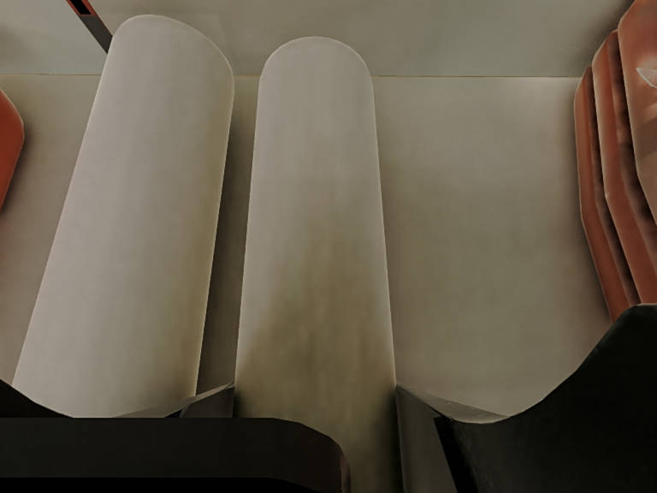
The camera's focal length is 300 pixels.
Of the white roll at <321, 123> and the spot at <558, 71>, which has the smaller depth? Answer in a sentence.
The nearer one is the white roll at <321, 123>.
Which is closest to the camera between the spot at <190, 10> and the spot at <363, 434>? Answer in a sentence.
It looks like the spot at <363, 434> is nearer.
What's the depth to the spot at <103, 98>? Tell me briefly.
13.3 cm, roughly.
